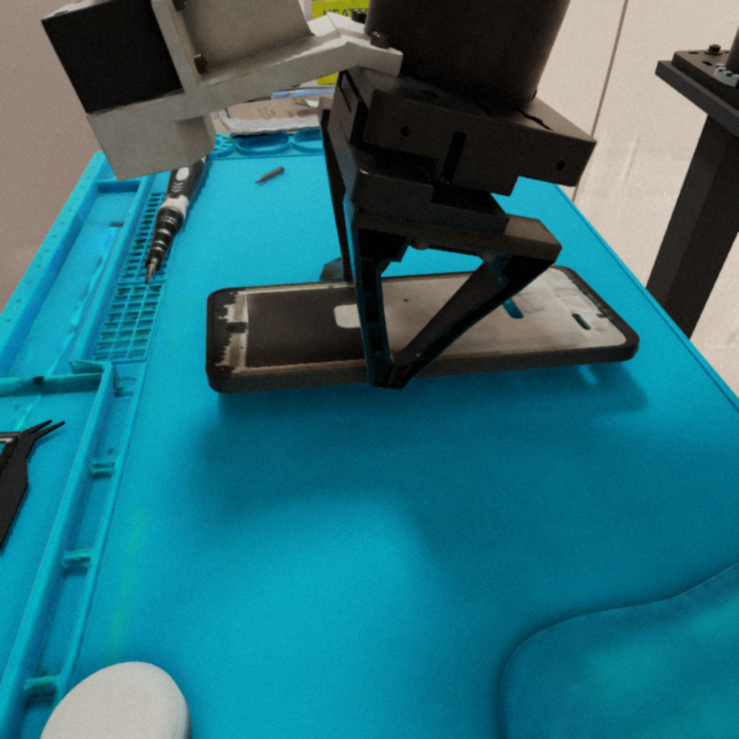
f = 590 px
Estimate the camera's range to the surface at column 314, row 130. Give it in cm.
45.7 cm

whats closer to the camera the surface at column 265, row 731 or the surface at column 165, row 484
The surface at column 265, row 731

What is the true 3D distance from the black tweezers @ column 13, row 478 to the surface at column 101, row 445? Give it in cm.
3.0 cm

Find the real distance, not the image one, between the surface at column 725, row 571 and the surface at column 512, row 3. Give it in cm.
17.4 cm

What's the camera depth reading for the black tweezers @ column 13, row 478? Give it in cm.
20.6 cm

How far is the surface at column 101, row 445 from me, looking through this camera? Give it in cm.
22.1 cm

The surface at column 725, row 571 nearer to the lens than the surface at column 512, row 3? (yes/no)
No

